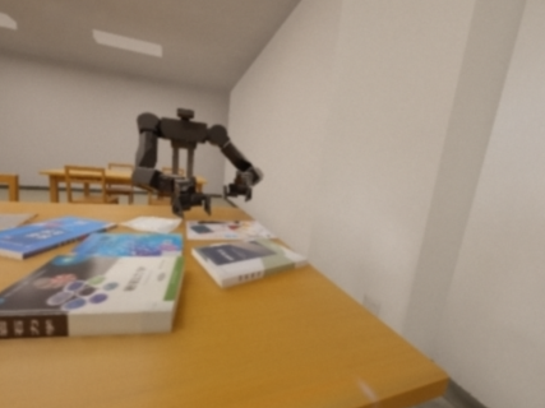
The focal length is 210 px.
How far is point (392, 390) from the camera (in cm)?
26.5
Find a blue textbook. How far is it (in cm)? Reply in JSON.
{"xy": [46, 235], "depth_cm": 60.4}
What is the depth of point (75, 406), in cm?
22.0
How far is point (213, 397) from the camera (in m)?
0.24
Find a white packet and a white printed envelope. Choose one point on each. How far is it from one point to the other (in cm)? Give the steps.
White packet: at (158, 226), depth ≈ 79.9 cm
White printed envelope: at (227, 233), depth ≈ 79.5 cm
Gap across the image ≈ 25.9 cm
Depth gap = 79.9 − 79.5 = 0.4 cm
Total distance = √(gap across the image² + depth gap²) = √(25.9² + 0.4²) = 25.9 cm
